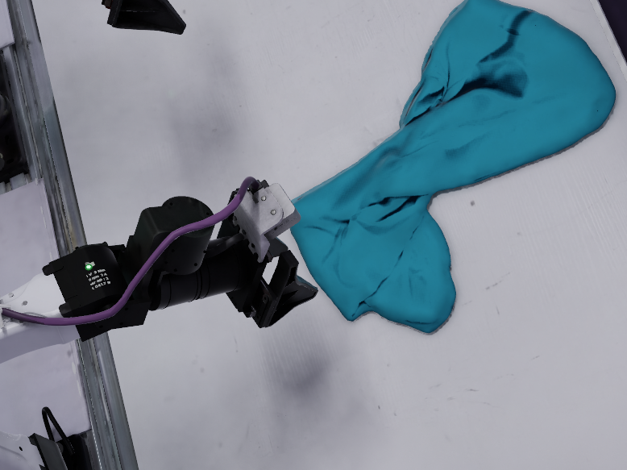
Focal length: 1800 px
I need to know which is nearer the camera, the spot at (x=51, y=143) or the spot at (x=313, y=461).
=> The spot at (x=313, y=461).
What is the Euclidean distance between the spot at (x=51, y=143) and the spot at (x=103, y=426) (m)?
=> 0.43 m.
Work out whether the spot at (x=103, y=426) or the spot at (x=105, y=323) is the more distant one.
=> The spot at (x=103, y=426).
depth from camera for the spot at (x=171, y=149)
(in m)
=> 2.33 m.
